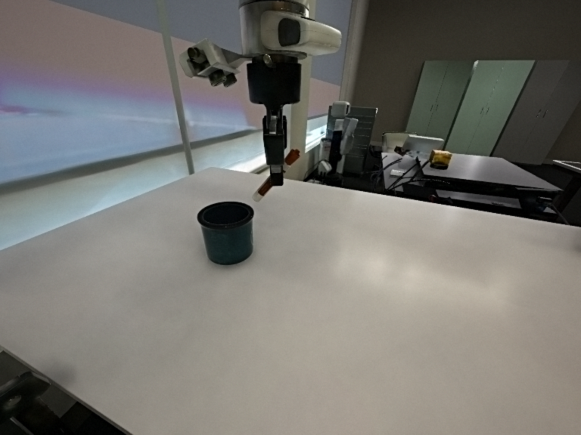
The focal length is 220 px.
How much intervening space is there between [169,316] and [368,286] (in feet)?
1.06

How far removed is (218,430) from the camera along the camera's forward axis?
8.47 inches

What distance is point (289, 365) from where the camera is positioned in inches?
10.59

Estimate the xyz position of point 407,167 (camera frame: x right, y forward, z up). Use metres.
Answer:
(0.736, 1.374, 0.317)

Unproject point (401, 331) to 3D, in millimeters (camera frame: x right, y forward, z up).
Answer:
(160, 316, -165)

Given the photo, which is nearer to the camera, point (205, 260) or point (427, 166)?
point (205, 260)

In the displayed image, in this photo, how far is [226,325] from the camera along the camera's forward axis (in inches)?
12.28

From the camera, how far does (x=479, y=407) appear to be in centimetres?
24.0

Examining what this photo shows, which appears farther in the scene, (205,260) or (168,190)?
(168,190)

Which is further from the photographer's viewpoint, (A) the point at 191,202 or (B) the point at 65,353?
(A) the point at 191,202

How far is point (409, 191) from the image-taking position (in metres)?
0.98

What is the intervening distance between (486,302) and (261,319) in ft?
1.24

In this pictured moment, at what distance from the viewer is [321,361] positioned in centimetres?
27.5

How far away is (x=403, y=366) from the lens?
27.4 centimetres

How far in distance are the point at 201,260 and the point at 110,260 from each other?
171 millimetres

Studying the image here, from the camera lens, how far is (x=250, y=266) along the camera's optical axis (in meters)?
0.42

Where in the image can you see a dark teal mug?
(227, 222)

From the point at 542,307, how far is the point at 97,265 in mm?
784
